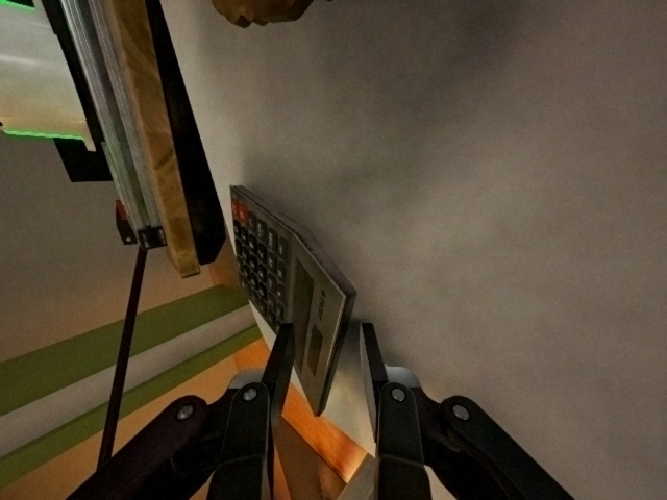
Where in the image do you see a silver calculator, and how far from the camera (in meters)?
(279,263), 0.139 meters

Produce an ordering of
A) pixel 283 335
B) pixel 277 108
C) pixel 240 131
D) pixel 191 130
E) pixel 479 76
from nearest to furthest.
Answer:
pixel 479 76 < pixel 283 335 < pixel 277 108 < pixel 240 131 < pixel 191 130

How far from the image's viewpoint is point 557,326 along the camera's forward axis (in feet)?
0.22

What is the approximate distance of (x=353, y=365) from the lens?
14.3 centimetres

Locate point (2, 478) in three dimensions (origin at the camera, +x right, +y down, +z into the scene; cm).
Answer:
(-141.5, 97.8, 94.5)

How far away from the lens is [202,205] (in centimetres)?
39.3

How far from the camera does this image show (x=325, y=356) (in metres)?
0.11

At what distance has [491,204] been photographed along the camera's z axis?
6.9cm

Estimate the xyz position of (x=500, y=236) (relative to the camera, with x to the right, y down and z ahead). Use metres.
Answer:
(0.053, -0.004, 0.070)

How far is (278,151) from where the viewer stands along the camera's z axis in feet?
0.45

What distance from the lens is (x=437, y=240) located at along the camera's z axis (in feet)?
0.28

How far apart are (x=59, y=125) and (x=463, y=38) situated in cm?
51.6

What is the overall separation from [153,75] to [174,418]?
1.315 feet

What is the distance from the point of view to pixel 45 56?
27.5cm

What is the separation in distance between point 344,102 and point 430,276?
0.08 metres

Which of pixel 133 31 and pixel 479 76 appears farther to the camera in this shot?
pixel 133 31

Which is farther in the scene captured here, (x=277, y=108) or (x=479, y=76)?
(x=277, y=108)

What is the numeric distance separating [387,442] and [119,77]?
498 mm
